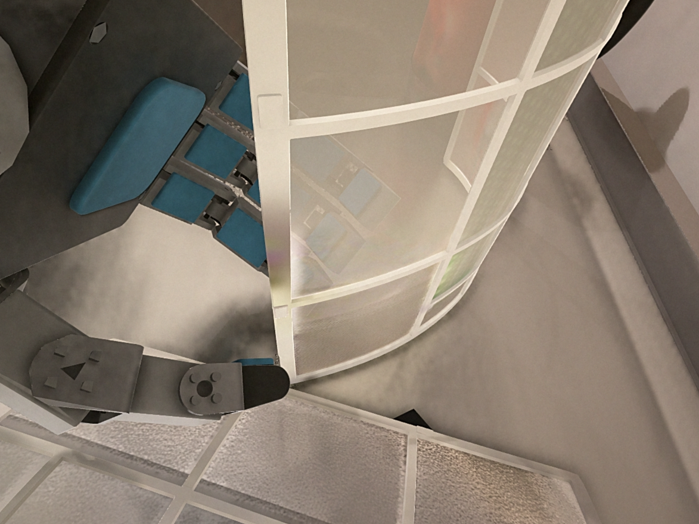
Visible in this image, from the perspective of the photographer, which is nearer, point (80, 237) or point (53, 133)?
point (53, 133)

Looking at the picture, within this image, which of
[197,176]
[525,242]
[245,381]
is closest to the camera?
[245,381]

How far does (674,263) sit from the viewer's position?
34.1 centimetres

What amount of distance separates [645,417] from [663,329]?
0.245 ft

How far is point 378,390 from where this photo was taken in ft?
0.962

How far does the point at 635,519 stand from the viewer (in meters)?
0.266

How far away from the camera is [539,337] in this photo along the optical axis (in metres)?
0.329

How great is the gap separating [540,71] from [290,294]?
0.131m

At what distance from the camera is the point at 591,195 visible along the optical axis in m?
0.415

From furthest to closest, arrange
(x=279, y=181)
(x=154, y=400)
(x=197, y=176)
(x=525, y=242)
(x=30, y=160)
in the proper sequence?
(x=525, y=242), (x=197, y=176), (x=154, y=400), (x=279, y=181), (x=30, y=160)

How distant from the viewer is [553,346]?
32.6 centimetres

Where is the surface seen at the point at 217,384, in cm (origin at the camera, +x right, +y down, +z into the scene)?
(-5.1, 4.8, 17.3)

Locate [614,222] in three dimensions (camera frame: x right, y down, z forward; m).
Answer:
(0.239, -0.036, 0.395)

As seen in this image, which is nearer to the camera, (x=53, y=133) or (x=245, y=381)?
(x=53, y=133)

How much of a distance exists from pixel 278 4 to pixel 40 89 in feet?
0.176

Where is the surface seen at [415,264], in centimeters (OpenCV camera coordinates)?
(3.3, 0.1, 22.3)

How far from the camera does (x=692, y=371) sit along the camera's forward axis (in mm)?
318

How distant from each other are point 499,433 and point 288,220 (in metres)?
0.217

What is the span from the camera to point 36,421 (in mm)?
158

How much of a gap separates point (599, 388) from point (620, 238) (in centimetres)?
14.6

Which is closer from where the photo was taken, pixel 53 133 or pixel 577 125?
pixel 53 133

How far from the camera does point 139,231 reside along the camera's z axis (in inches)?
13.46

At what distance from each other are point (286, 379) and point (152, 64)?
13.5cm
